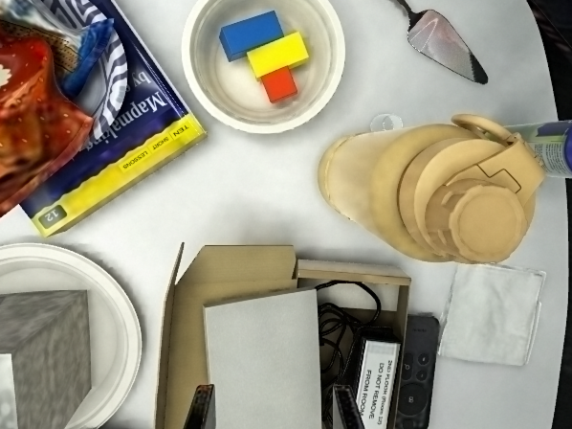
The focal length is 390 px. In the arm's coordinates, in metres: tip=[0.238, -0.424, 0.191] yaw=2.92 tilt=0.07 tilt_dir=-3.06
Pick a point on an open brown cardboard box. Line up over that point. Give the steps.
Open brown cardboard box: at (224, 276)
Where the gripper would land: (260, 259)
Error right in the image ≈ -0.034 m
Error up in the image ≈ -0.014 m
Image right, in the arm's axes = (cos(yaw), sin(yaw)) = (cos(2.92), sin(2.92)) = (-0.976, 0.220)
Image up, in the arm's axes = (-sin(yaw), cos(yaw)) = (-0.220, -0.976)
Move = error right · image right + error up · image up = -0.034 · (-0.976, 0.220) + (-0.014) · (-0.220, -0.976) = (0.036, 0.006) m
New position = tip + move = (0.238, -0.424) + (0.036, 0.006) = (0.274, -0.418) m
Distance to move = √(0.036² + 0.006²) = 0.036 m
Lined up to begin with (within 0.02 m)? 0.036 ≥ 0.02, so no
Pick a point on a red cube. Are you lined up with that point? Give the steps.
Red cube: at (281, 77)
Where the gripper would land: (260, 259)
Error right in the image ≈ 0.023 m
Error up in the image ≈ 0.178 m
Image right, in the arm's axes = (cos(yaw), sin(yaw)) = (cos(2.92), sin(2.92)) = (-0.976, 0.220)
Image up, in the arm's axes = (-sin(yaw), cos(yaw)) = (-0.220, -0.976)
Move = error right · image right + error up · image up = 0.023 · (-0.976, 0.220) + 0.178 · (-0.220, -0.976) = (-0.062, -0.169) m
New position = tip + move = (0.238, -0.424) + (-0.062, -0.169) = (0.176, -0.593) m
Distance to move = √((-0.062)² + (-0.169)²) = 0.180 m
Lined up (within 0.02 m)? 0.180 ≥ 0.02, so no
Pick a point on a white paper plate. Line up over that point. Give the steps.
White paper plate: at (121, 347)
Where the gripper would land: (260, 259)
Error right in the image ≈ -0.151 m
Error up in the image ≈ -0.111 m
Image right, in the arm's axes = (cos(yaw), sin(yaw)) = (cos(2.92), sin(2.92)) = (-0.976, 0.220)
Image up, in the arm's axes = (-sin(yaw), cos(yaw)) = (-0.220, -0.976)
Move = error right · image right + error up · image up = -0.151 · (-0.976, 0.220) + (-0.111) · (-0.220, -0.976) = (0.172, 0.075) m
New position = tip + move = (0.238, -0.424) + (0.172, 0.075) = (0.410, -0.349) m
Distance to move = √(0.172² + 0.075²) = 0.188 m
Lined up to begin with (within 0.02 m)? 0.188 ≥ 0.02, so no
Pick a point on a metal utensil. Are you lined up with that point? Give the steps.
Metal utensil: at (447, 52)
Where the gripper would land: (260, 259)
Error right in the image ≈ 0.213 m
Error up in the image ≈ 0.214 m
Image right, in the arm's axes = (cos(yaw), sin(yaw)) = (cos(2.92), sin(2.92)) = (-0.976, 0.220)
Image up, in the arm's axes = (-sin(yaw), cos(yaw)) = (-0.220, -0.976)
Move = error right · image right + error up · image up = 0.213 · (-0.976, 0.220) + 0.214 · (-0.220, -0.976) = (-0.255, -0.162) m
New position = tip + move = (0.238, -0.424) + (-0.255, -0.162) = (-0.017, -0.586) m
Distance to move = √((-0.255)² + (-0.162)²) = 0.302 m
Lined up (within 0.02 m)? 0.302 ≥ 0.02, so no
